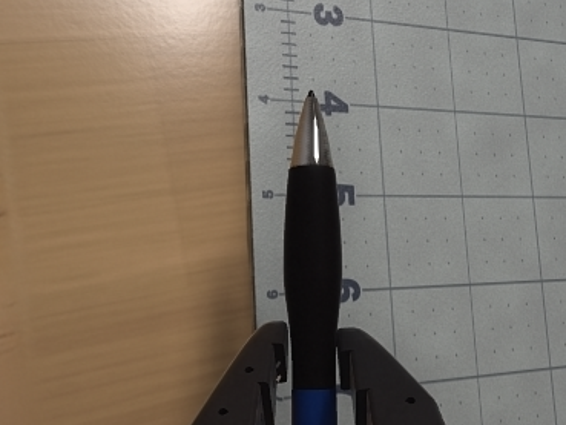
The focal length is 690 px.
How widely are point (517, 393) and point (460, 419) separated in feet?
0.066

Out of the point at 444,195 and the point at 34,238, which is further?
the point at 444,195

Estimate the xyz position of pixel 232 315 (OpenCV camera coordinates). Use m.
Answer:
(-0.012, 0.025, 0.174)

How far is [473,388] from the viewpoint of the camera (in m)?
0.189

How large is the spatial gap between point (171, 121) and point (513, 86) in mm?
106

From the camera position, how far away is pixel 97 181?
0.168 m

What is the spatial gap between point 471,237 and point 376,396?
90 mm

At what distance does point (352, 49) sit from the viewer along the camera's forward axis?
7.56 inches

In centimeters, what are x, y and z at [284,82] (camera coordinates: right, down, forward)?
(0.0, -3.5, 18.4)

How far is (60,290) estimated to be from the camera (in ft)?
0.531

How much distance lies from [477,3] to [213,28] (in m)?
0.084

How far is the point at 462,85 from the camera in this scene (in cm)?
20.3

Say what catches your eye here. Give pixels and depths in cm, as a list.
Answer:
- pen (321, 233): 13.6 cm

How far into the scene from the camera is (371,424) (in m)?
0.115

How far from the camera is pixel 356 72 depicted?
191 millimetres

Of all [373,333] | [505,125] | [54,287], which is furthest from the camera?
[505,125]

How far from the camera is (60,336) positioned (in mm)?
160

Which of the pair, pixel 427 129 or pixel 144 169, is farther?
pixel 427 129
